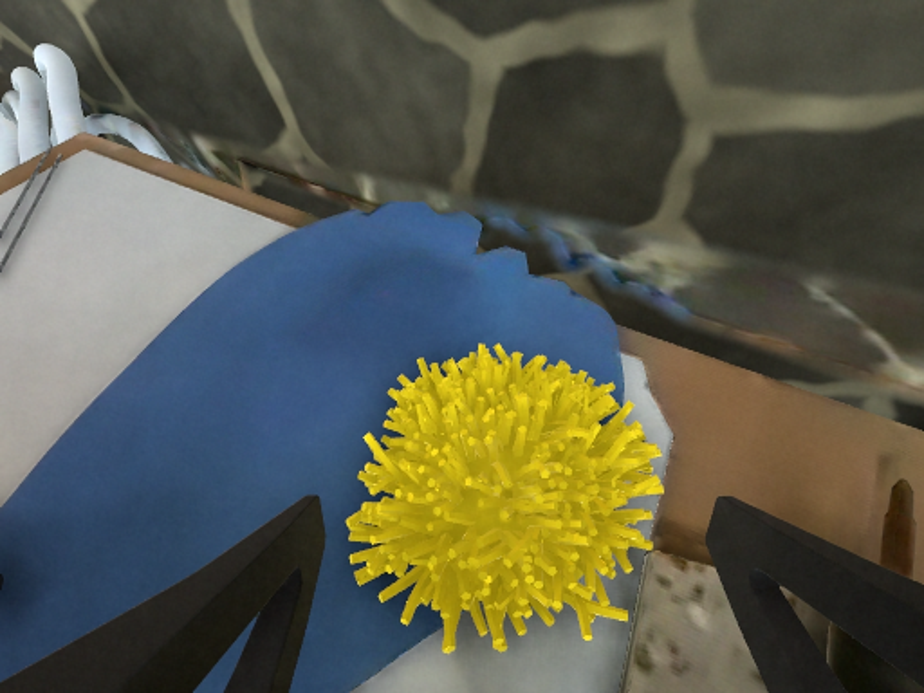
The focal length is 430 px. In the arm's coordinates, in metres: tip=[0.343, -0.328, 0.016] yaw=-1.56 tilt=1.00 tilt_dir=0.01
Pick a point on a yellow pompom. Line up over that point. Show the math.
Yellow pompom: at (526, 491)
Where the gripper would land: (505, 541)
Offset right in the picture ≈ 0.006 m
Offset up in the picture ≈ 0.011 m
Picture right, in the arm's axes = (cos(yaw), sin(yaw)) = (cos(-1.56), sin(-1.56)) = (0.011, -1.000)
Picture up, in the arm's axes = (-sin(yaw), cos(yaw)) = (1.000, 0.011)
Move = offset right × picture right + offset up × picture up = 0.006 × (0.011, -1.000) + 0.011 × (1.000, 0.011) = (0.011, -0.006) m
Goal = tip + move = (0.343, -0.328) + (0.011, -0.006) = (0.354, -0.334) m
Distance to move = √(0.011² + (-0.006)²) = 0.013 m
Lined up before the move (within 0.02 m)? 0.013 < 0.02, so yes
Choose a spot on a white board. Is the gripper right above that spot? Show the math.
White board: at (91, 267)
Where the gripper would land: (505, 541)
Offset right in the picture ≈ -0.209 m
Offset up in the picture ≈ 0.139 m
Picture right, in the arm's axes = (cos(yaw), sin(yaw)) = (cos(-1.56), sin(-1.56)) = (0.011, -1.000)
Picture up, in the arm's axes = (-sin(yaw), cos(yaw)) = (1.000, 0.011)
Move = offset right × picture right + offset up × picture up = -0.209 × (0.011, -1.000) + 0.139 × (1.000, 0.011) = (0.137, 0.211) m
Goal = tip + move = (0.343, -0.328) + (0.137, 0.211) = (0.480, -0.117) m
Distance to move = √(0.137² + 0.211²) = 0.252 m
Lined up (within 0.02 m)? 0.252 ≥ 0.02, so no
